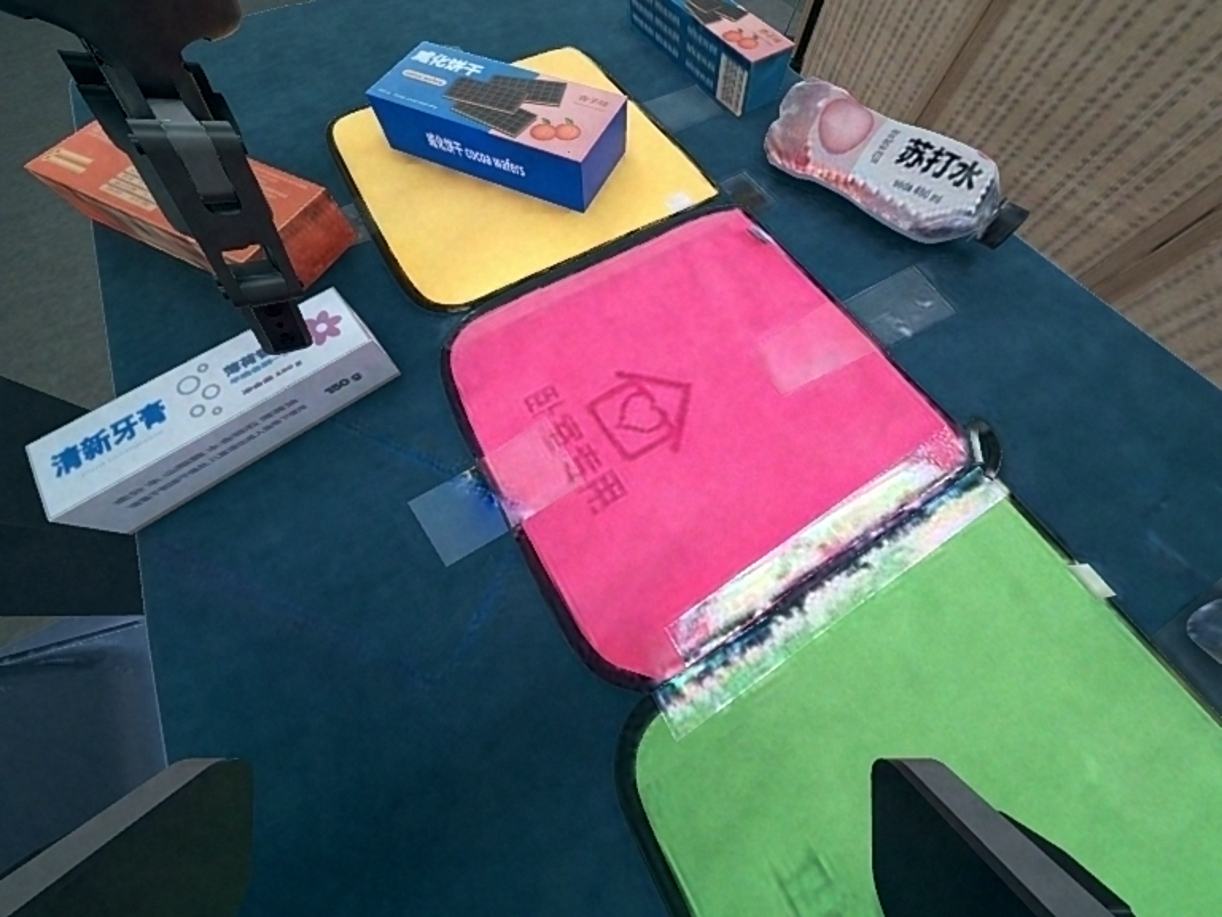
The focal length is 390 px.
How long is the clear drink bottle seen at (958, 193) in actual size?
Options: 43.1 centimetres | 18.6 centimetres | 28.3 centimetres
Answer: 18.6 centimetres
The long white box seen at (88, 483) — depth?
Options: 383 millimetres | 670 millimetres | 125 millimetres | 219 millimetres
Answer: 219 millimetres
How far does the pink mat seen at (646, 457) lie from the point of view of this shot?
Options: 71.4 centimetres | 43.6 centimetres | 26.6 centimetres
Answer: 26.6 centimetres
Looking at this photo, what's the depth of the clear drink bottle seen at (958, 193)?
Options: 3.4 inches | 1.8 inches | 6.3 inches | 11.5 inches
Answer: 11.5 inches
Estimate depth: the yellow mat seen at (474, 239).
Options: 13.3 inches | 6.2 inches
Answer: 13.3 inches
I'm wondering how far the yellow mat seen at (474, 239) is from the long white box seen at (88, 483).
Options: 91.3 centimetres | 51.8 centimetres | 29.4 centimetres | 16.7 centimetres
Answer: 29.4 centimetres
